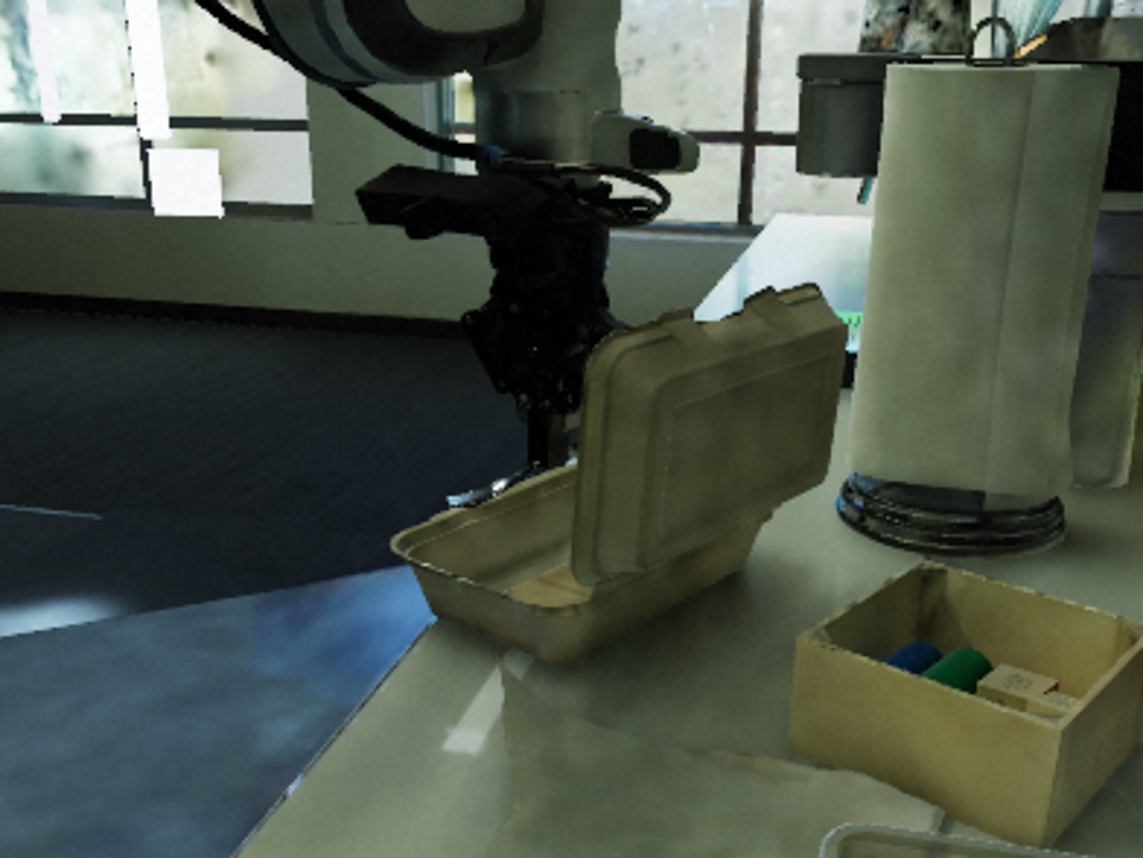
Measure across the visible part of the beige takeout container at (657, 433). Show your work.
Real size: about 28.1 cm
Edges: (481, 634), (827, 303)
Apparent size = sqrt((827 - 481)^2 + (634 - 303)^2) = 479 px
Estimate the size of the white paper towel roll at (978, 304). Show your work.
Real size: about 27.6 cm
Edges: (959, 489), (1004, 64)
Apparent size = sqrt((1004 - 959)^2 + (489 - 64)^2) = 427 px
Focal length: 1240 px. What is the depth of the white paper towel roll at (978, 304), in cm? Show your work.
Distance = focal length * real size / apparent size = 1240 * 27.6 / 427 = 80.1 cm
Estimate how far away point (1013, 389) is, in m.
0.82
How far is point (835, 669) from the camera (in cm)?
58.9
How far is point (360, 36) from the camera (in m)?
0.63
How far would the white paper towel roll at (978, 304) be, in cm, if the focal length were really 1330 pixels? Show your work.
Distance = focal length * real size / apparent size = 1330 * 27.6 / 427 = 86.0 cm
